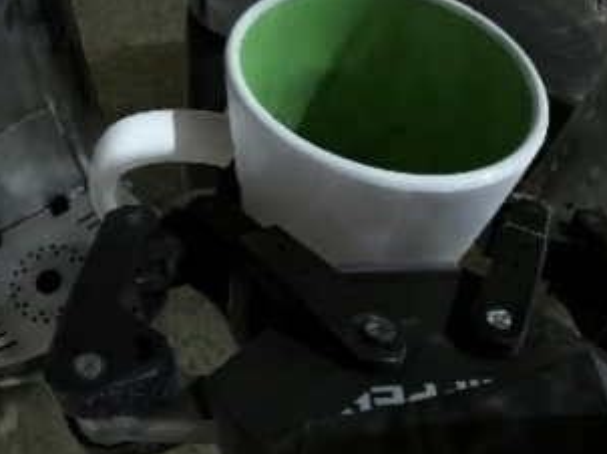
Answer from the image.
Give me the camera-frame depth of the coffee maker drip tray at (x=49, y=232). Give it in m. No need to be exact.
0.27 m
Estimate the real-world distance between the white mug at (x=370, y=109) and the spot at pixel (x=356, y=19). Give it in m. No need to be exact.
0.04 m
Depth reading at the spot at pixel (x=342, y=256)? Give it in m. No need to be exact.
0.11 m
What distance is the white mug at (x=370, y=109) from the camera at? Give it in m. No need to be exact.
0.17 m
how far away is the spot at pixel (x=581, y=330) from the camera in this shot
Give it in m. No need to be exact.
0.12 m
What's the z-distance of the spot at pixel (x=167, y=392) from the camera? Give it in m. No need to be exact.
0.07 m
